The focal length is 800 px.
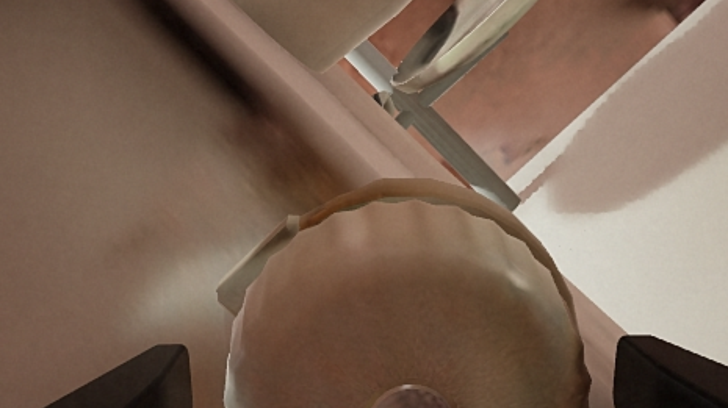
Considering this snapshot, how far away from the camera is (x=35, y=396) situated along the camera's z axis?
0.121 m

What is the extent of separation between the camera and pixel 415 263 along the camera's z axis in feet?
0.302

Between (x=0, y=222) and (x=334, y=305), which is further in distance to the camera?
(x=0, y=222)

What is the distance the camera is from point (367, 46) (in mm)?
443

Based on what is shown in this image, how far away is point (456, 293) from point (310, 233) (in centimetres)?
2.1

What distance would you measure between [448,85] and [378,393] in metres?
0.361

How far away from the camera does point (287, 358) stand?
9.4 cm

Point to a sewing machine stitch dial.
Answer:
(349, 393)

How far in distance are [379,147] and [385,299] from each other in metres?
0.048

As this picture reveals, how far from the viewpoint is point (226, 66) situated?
4.22 inches

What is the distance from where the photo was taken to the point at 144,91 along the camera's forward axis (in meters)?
0.108

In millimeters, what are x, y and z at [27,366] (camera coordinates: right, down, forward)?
(-50, 24, 120)

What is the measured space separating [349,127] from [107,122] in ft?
0.123

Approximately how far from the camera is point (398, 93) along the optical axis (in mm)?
449

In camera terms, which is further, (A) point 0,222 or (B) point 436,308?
(A) point 0,222

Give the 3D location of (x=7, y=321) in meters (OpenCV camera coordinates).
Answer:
(-0.053, 0.017, 0.118)

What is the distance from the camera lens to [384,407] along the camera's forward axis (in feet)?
0.315
